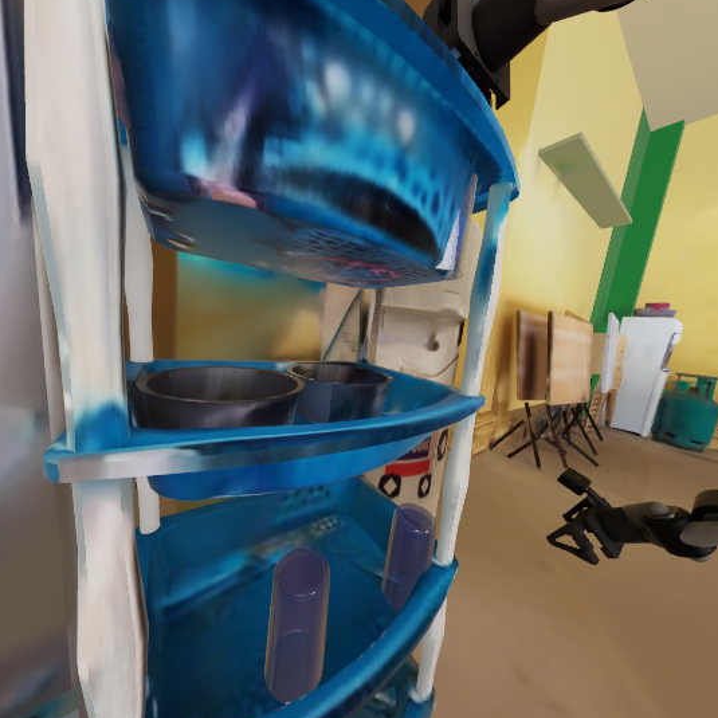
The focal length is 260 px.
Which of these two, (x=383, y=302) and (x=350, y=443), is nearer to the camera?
(x=350, y=443)

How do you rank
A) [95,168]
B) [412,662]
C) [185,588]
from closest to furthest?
[95,168] < [185,588] < [412,662]

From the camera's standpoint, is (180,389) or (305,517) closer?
(180,389)

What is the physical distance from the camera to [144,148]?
0.15 metres

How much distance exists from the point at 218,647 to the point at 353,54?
0.59 m

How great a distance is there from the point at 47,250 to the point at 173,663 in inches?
17.36

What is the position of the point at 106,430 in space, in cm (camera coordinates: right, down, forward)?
(-12.9, 3.7, 11.8)

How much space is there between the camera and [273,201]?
0.583 ft

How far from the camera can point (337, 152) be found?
186 millimetres

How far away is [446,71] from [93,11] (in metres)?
0.20

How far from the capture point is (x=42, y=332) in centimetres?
20.1

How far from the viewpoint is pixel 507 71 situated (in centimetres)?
30.8

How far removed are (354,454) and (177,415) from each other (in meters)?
0.16

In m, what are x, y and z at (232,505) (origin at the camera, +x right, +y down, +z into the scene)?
(-0.231, 0.266, 0.430)

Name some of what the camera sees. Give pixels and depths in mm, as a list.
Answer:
- transparent glass (403, 558): 361 mm

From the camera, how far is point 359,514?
538mm

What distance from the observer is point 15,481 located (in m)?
0.20

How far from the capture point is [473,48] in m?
0.26
